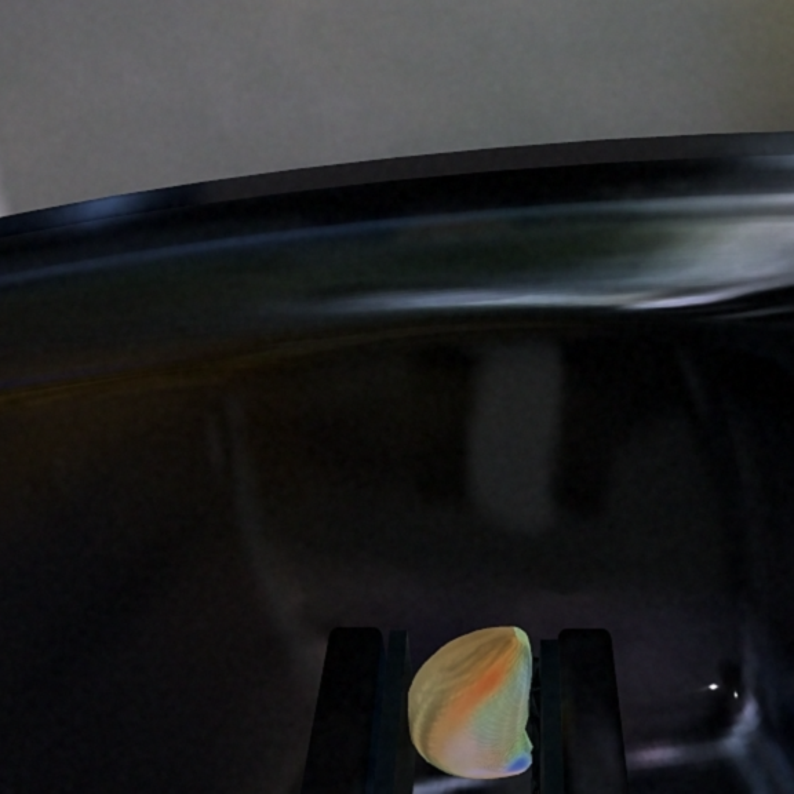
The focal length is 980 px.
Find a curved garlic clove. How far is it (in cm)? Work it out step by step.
Location: (465, 678)
Edge pixels: (408, 703), (527, 703)
Span in pixels = 527 - 408 = 119 px
Physical span: about 1.4 cm
Depth = focal length * physical span / span in pixels = 980 * 1.4 / 119 = 11.5 cm
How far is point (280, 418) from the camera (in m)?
0.131
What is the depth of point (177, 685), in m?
0.137
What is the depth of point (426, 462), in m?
0.133
